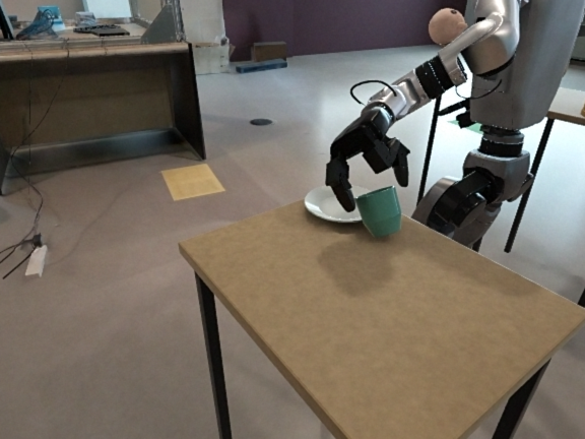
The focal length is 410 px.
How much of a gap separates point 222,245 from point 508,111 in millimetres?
645

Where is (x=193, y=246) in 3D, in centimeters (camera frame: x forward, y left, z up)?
(61.2, 15.0, -4.1)

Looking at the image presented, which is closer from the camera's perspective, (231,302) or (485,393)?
(485,393)

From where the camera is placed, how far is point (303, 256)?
0.591 m

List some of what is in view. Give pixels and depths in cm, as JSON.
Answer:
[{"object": "cup", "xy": [384, 210], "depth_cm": 59.4}]

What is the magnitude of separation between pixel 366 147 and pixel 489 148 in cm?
48.9

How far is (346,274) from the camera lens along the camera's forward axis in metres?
0.555

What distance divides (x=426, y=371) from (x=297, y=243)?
26.8 centimetres

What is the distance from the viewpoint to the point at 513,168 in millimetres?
897

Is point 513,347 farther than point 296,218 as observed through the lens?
No

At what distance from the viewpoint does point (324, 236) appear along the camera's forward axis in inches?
25.11

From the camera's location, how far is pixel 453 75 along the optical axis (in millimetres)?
618

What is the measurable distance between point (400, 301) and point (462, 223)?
472 millimetres

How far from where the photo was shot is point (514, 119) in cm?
84.0

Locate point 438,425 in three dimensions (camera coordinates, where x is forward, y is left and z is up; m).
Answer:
(0.369, -0.132, -0.186)

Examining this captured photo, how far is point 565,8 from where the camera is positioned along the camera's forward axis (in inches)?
29.77

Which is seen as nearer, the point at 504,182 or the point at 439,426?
the point at 439,426

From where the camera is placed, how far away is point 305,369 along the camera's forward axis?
42.1 cm
